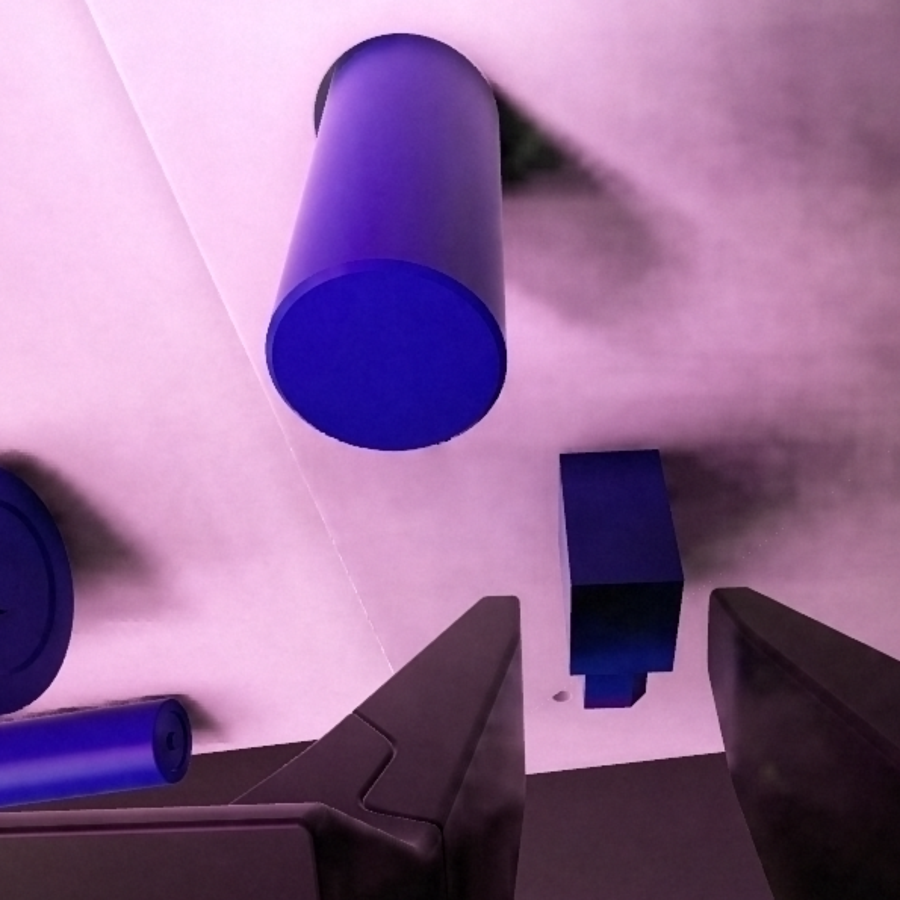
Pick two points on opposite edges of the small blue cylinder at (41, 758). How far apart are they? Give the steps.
Real size ≈ 1.5 cm
Endpoints: (36, 717), (48, 801)
Apparent size = √((48 − 36)² + (801 − 717)²) = 85 px
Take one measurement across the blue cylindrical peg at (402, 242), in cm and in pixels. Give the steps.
Real size ≈ 1.5 cm
Endpoints: (290, 242), (503, 242)
Apparent size = 503 − 290 = 213 px
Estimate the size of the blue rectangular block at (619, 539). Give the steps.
Real size ≈ 3.2 cm
Endpoints: (612, 450), (633, 704)
Apparent size = √((633 − 612)² + (704 − 450)²) = 255 px
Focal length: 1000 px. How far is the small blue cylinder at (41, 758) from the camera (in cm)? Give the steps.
Distance = focal length × real size / apparent size = 1000 × 1.5 / 85 = 17.6 cm
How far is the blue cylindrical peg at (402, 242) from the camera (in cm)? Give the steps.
Distance = focal length × real size / apparent size = 1000 × 1.5 / 213 = 7.0 cm
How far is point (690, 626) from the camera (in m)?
0.15
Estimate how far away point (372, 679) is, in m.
0.18
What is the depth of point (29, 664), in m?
0.13
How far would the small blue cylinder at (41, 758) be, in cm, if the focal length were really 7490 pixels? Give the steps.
Distance = focal length × real size / apparent size = 7490 × 1.5 / 85 = 132.2 cm
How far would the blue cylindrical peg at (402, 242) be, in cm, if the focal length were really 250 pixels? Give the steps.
Distance = focal length × real size / apparent size = 250 × 1.5 / 213 = 1.8 cm
